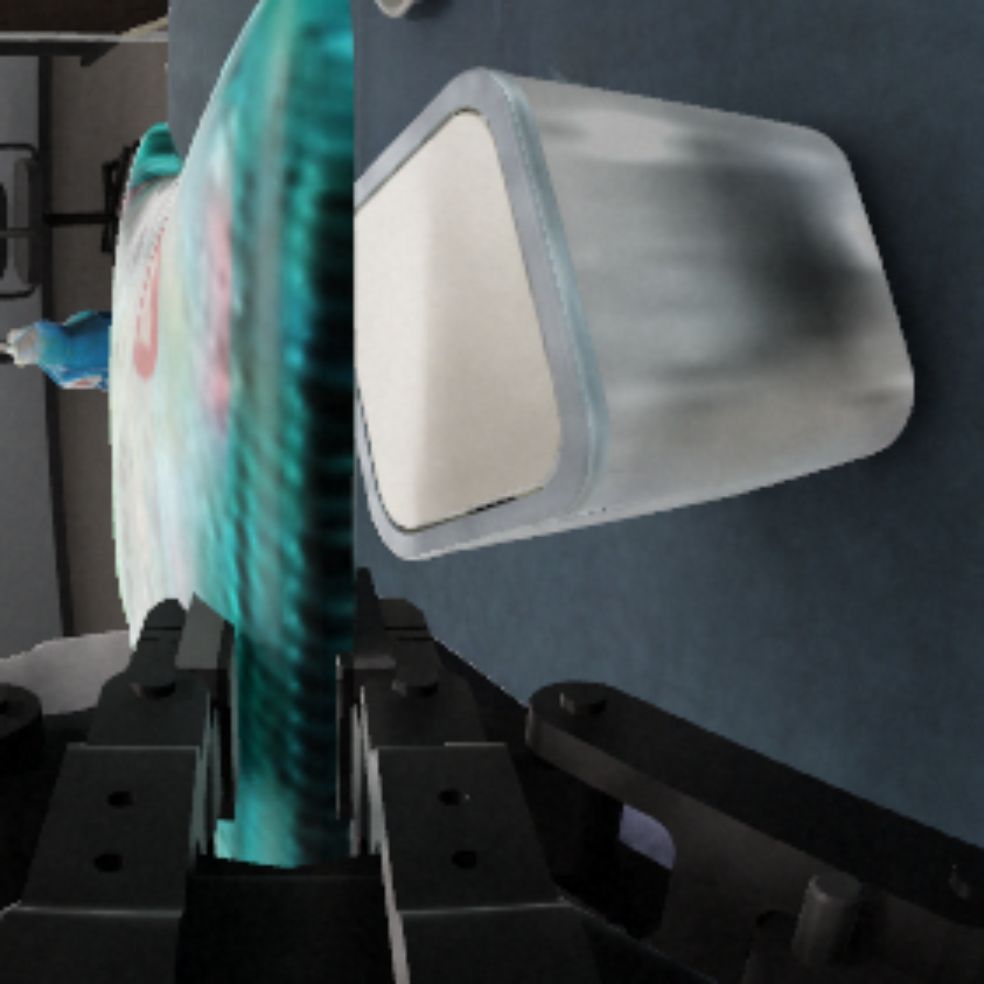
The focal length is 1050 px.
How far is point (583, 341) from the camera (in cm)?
27.5
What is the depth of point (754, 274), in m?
0.315
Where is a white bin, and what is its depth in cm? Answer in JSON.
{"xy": [660, 376], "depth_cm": 28.5}
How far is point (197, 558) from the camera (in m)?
0.140
